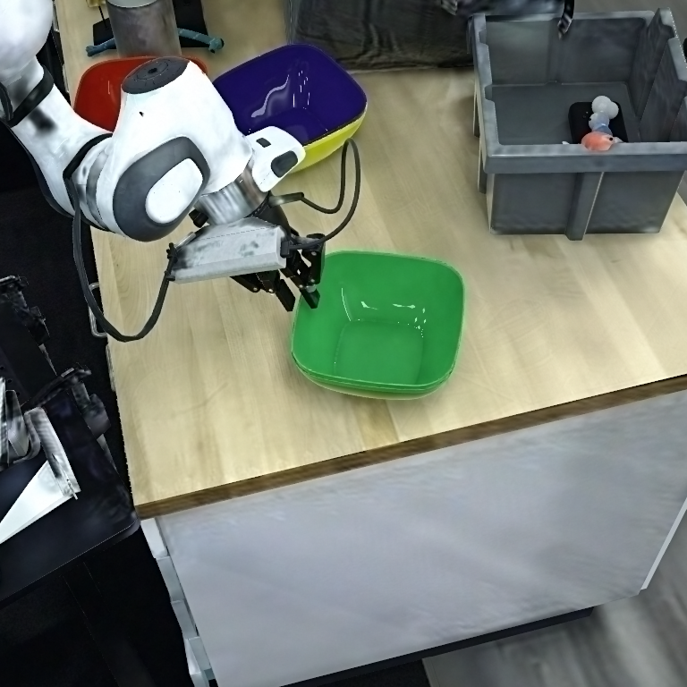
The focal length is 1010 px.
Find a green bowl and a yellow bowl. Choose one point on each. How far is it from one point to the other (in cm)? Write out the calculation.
Green bowl: pixel (371, 338), depth ≈ 127.7 cm
Yellow bowl: pixel (325, 148), depth ≈ 143.5 cm
Difference in the image plane ≈ 27.5 cm
Depth difference = 143.5 - 127.7 = 15.8 cm
Total distance = √(difference in the image plane² + depth difference²) = √(27.5² + 15.8²) = 31.7 cm
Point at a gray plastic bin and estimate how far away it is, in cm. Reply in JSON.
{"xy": [517, 94], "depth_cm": 153.9}
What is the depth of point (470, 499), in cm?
141.4
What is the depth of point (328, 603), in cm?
158.1
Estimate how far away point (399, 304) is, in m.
1.282
